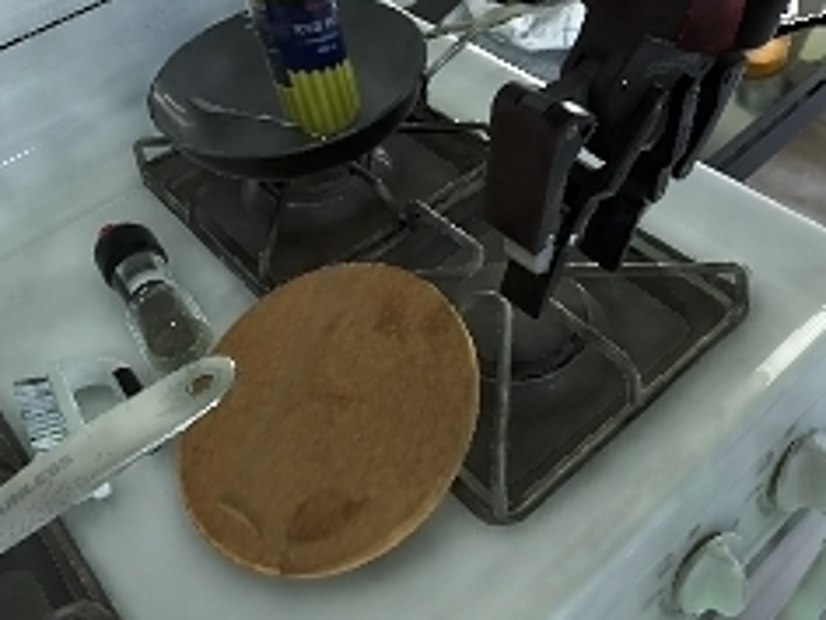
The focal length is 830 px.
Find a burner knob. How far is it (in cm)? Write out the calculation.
Location: (722, 551)
Opposite edges: (676, 574), (745, 574)
Apparent size = 745 - 676 = 69 px
Physical size: about 3.6 cm
Depth = focal length * physical size / apparent size = 830 * 3.6 / 69 = 43.3 cm
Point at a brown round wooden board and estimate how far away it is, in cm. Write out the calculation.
Location: (309, 474)
Opposite edges: (270, 577), (392, 266)
Apparent size = sqrt((392 - 270)^2 + (577 - 266)^2) = 334 px
Physical size: about 18.0 cm
Depth = focal length * physical size / apparent size = 830 * 18.0 / 334 = 44.7 cm
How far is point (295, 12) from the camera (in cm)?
53.2
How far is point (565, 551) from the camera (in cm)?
41.6
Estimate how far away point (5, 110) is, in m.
0.65
